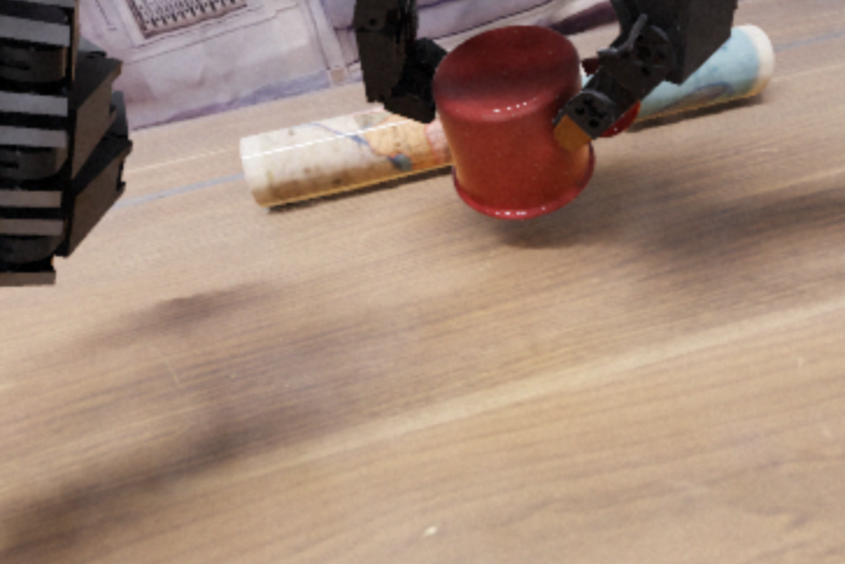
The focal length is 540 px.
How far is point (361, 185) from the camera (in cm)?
46.2
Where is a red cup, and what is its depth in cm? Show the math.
Location: (508, 159)
Edge pixels: (515, 25), (515, 219)
Span in pixels = 219 - 25 = 194 px
Physical span: about 11.2 cm
Distance = focal length * physical span / span in pixels = 540 * 11.2 / 194 = 31.2 cm
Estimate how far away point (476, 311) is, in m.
0.294
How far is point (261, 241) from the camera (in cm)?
40.7
